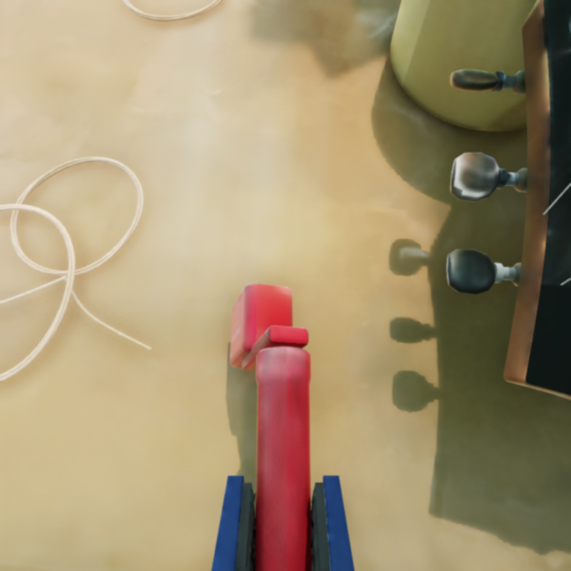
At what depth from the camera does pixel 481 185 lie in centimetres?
13.8

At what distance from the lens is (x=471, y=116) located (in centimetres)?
20.8

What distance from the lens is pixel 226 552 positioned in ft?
0.299

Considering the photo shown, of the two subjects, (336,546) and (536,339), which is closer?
(336,546)

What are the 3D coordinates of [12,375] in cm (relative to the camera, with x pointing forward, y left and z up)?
(17.6, 10.8, -3.5)

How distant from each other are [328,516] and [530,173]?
0.361 feet

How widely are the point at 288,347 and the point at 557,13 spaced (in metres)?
0.122

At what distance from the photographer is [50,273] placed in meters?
0.191

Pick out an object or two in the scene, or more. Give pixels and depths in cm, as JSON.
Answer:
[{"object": "string coil", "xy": [137, 183], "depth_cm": 20.5}, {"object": "coiled guitar strings", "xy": [42, 213], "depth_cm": 19.6}, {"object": "red string winder", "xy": [268, 336], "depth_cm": 12.1}]

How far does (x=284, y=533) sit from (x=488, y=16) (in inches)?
7.26

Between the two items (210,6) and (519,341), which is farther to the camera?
(210,6)

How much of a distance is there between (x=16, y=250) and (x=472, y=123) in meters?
0.215

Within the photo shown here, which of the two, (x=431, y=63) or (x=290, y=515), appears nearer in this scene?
(x=290, y=515)

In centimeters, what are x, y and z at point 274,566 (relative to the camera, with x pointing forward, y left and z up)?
(10.1, 0.2, -6.3)

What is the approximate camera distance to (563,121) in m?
0.124

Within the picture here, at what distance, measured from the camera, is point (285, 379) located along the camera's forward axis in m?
0.116

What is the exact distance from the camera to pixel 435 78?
0.661 feet

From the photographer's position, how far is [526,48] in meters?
0.137
